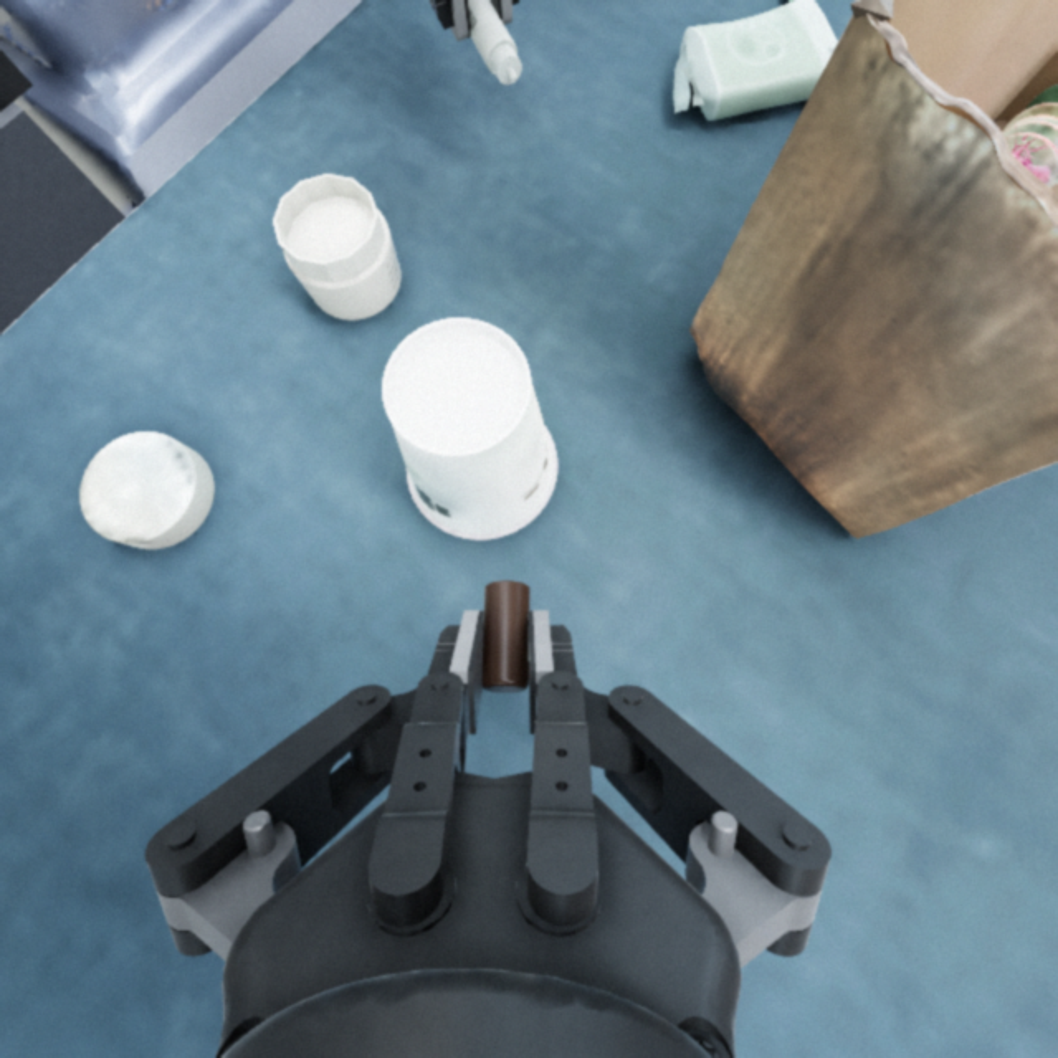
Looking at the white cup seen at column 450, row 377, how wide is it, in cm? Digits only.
5.2

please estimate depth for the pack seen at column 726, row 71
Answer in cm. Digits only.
29.9

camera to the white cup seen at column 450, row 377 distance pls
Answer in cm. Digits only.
20.1

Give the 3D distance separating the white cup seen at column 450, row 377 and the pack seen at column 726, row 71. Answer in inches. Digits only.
9.8

